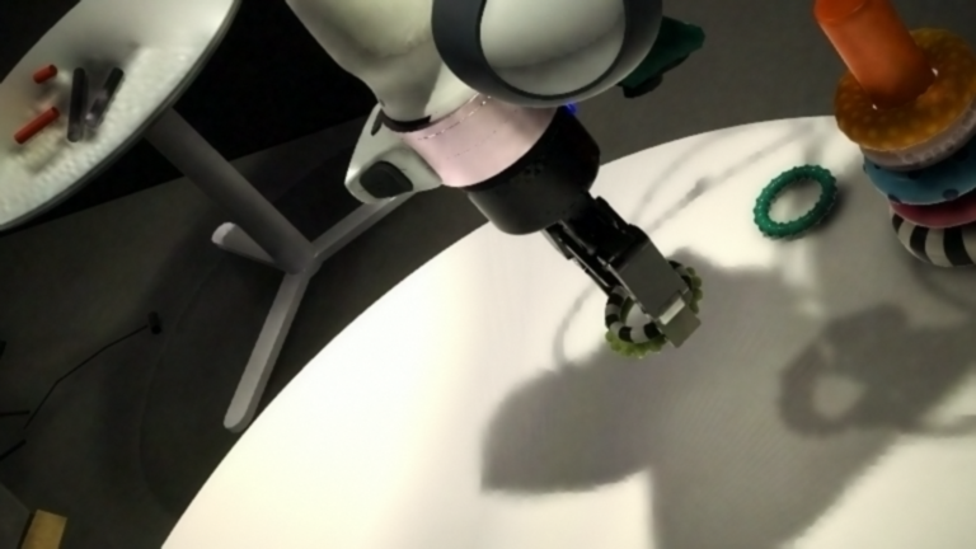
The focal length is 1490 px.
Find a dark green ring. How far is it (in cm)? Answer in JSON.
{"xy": [764, 224], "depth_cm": 103.8}
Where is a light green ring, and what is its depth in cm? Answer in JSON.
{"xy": [655, 347], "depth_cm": 88.4}
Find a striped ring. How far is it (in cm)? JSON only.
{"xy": [644, 334], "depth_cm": 88.4}
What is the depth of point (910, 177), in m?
0.89
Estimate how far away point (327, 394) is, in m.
1.25
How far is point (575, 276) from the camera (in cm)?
114.7
